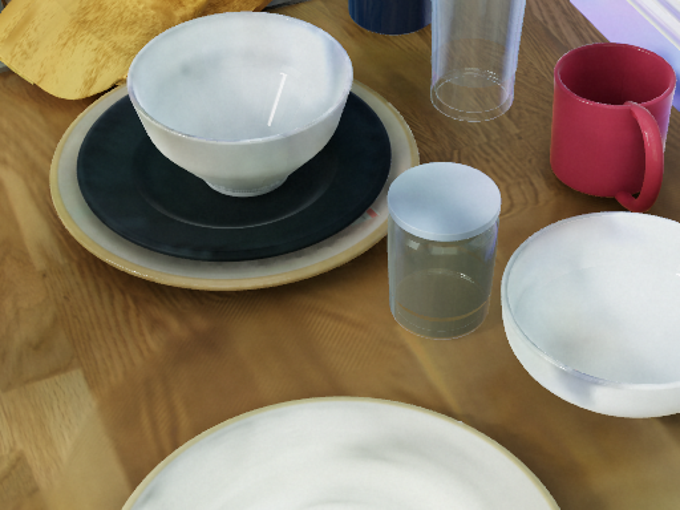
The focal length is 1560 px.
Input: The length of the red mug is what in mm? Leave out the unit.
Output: 111
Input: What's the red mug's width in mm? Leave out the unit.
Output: 79
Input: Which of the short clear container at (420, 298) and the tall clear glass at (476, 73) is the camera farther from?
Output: tall clear glass
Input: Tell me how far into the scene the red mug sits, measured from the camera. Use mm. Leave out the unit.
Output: 1047
